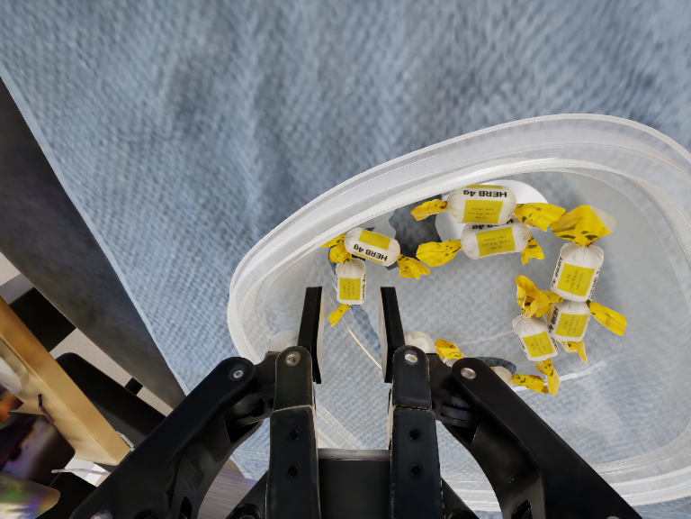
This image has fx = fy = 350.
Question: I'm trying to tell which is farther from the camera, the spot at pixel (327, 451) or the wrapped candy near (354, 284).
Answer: the wrapped candy near (354, 284)

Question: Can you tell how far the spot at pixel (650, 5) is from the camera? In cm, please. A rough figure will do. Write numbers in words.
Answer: eleven centimetres

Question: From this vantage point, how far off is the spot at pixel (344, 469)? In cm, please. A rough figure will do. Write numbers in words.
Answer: nine centimetres

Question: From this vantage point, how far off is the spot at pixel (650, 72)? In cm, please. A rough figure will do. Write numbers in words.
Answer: eleven centimetres

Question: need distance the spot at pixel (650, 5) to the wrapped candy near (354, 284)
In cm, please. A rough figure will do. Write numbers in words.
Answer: fourteen centimetres

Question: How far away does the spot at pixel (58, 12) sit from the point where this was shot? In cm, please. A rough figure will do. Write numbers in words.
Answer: fourteen centimetres

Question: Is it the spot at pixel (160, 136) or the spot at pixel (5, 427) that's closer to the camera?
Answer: the spot at pixel (160, 136)

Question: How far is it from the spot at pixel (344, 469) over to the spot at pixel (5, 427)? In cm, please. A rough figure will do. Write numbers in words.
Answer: fifty-four centimetres

